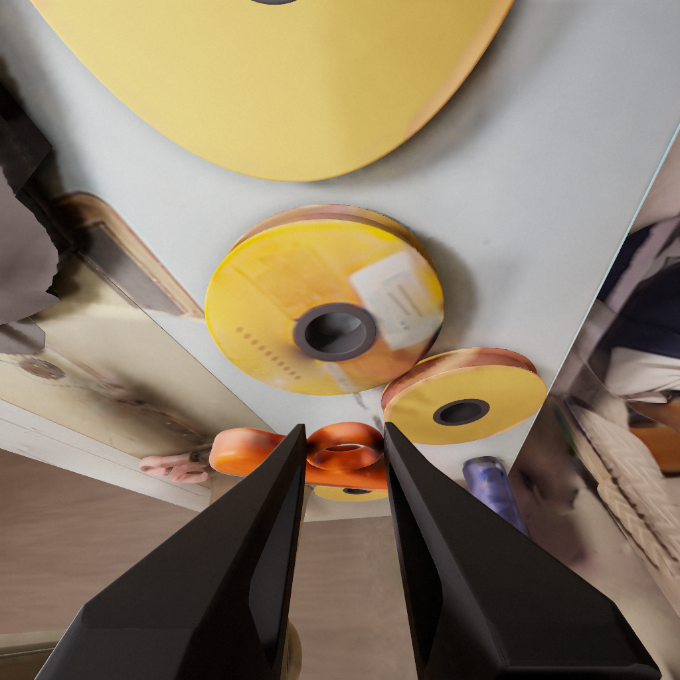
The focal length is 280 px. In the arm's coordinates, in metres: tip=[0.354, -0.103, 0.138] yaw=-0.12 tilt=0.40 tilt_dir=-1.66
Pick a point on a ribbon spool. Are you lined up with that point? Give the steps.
Ribbon spool: pixel (491, 384)
Going straight down, the gripper lands at: (341, 314)
Gap right in the image: about 0.099 m
Gap up in the image: about -0.055 m
Image right, in the arm's axes = (cos(yaw), sin(yaw)) = (cos(-0.12), sin(-0.12)) = (0.993, -0.120)
Image up, in the arm's axes = (-sin(yaw), cos(yaw)) = (0.120, 0.993)
Move = gap right * image right + gap up * image up = 0.099 * (0.993, -0.120) + (-0.055) * (0.120, 0.993) = (0.092, -0.066) m
Goal = tip + move = (0.354, -0.103) + (0.092, -0.066) = (0.446, -0.169) m
Length of the move = sqrt(0.092^2 + (-0.066)^2) = 0.113 m
Lined up (within 0.02 m)? 0.113 >= 0.02, so no
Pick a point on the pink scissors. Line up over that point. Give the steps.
Pink scissors: pixel (151, 463)
Going straight down, the gripper lands at: (341, 314)
Gap right in the image: about -0.216 m
Gap up in the image: about -0.206 m
Image right, in the arm's axes = (cos(yaw), sin(yaw)) = (cos(-0.12), sin(-0.12)) = (0.993, -0.120)
Image up, in the arm's axes = (-sin(yaw), cos(yaw)) = (0.120, 0.993)
Move = gap right * image right + gap up * image up = -0.216 * (0.993, -0.120) + (-0.206) * (0.120, 0.993) = (-0.239, -0.179) m
Goal = tip + move = (0.354, -0.103) + (-0.239, -0.179) = (0.115, -0.282) m
Length of the move = sqrt((-0.239)^2 + (-0.179)^2) = 0.299 m
Lined up before moving (within 0.02 m)? 0.299 >= 0.02, so no
